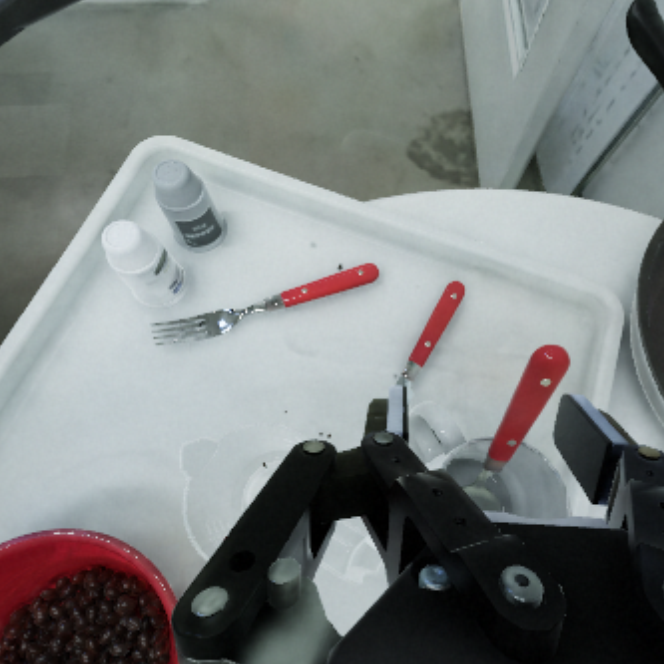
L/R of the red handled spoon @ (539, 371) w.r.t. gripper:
right
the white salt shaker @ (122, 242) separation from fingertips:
0.27 m
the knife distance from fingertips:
0.21 m
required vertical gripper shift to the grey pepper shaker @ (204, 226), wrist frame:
up 0.05 m
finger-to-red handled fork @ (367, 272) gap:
0.23 m
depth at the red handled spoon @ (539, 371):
0.20 m
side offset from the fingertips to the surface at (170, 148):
left 0.23 m
